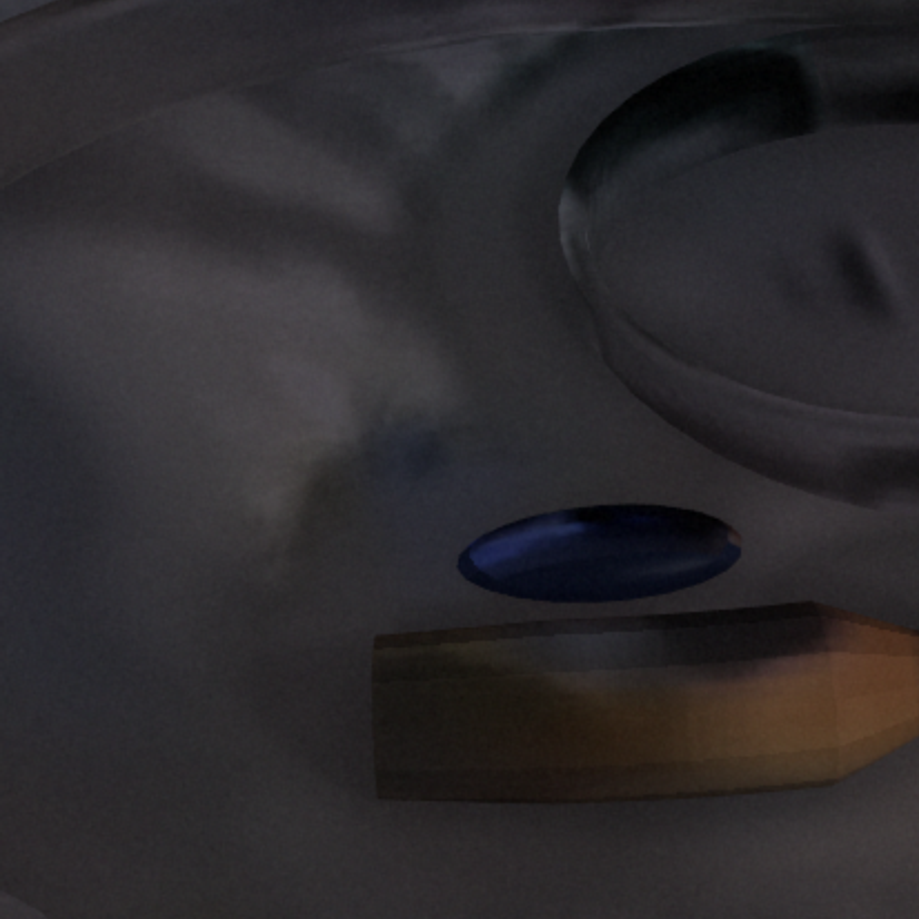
How much length does the dark blue oval disc have in centimetres?
Answer:
Tip to tip, the dark blue oval disc measures about 3.2 cm.
